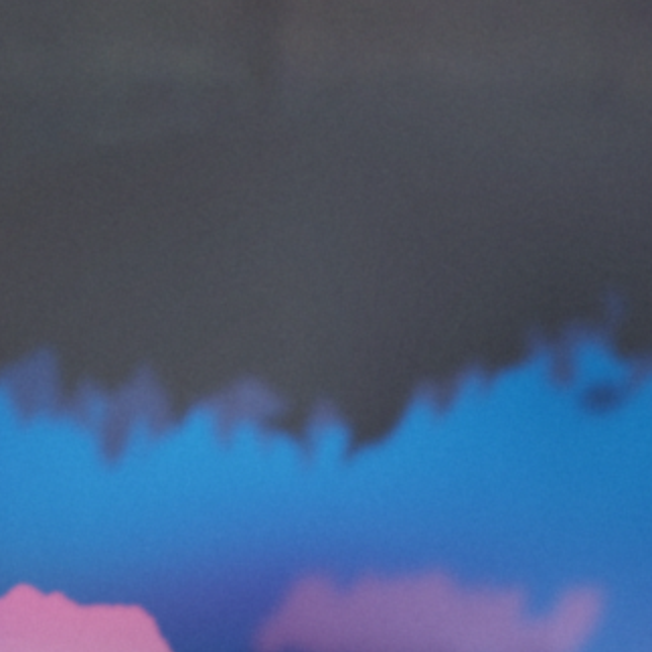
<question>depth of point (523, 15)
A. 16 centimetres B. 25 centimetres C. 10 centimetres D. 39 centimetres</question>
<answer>D. 39 centimetres</answer>
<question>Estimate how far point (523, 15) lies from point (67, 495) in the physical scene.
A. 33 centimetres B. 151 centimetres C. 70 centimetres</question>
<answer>A. 33 centimetres</answer>
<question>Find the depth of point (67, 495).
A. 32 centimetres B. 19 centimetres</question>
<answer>A. 32 centimetres</answer>
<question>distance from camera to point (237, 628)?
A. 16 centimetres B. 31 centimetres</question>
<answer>B. 31 centimetres</answer>
